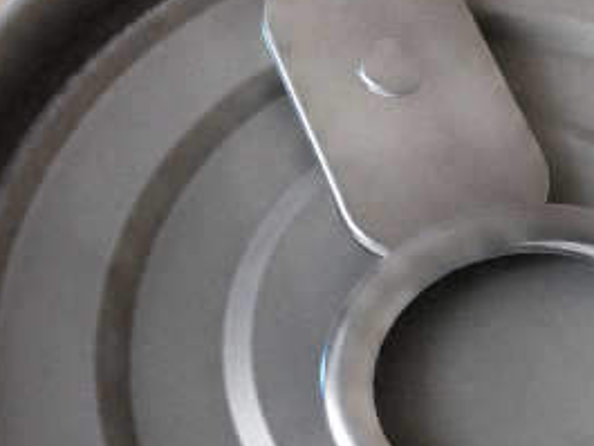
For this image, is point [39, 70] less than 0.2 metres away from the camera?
Yep.
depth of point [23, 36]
0.088 metres.
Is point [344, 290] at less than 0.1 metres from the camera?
Yep.
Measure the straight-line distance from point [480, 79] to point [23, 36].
0.026 metres.
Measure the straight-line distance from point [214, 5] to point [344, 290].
0.020 metres.
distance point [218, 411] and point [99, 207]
0.013 metres.
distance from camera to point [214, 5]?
0.092 metres.
